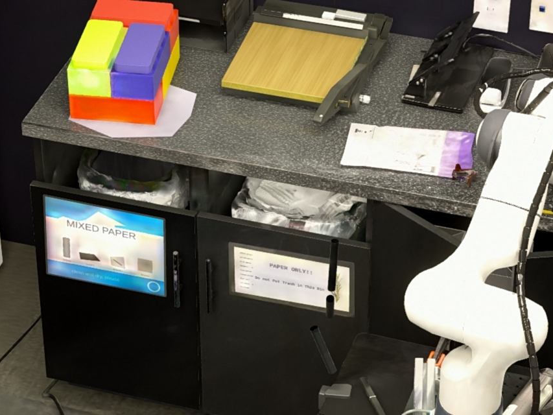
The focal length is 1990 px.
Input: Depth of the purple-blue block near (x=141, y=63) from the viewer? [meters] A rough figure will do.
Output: approx. 4.3 m
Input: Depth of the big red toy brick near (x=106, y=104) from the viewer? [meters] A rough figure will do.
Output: approx. 4.4 m
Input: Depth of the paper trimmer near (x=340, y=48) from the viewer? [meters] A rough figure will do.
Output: approx. 4.6 m
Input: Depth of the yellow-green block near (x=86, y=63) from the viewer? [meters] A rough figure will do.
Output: approx. 4.3 m
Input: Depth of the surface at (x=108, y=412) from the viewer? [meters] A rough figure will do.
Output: approx. 4.9 m
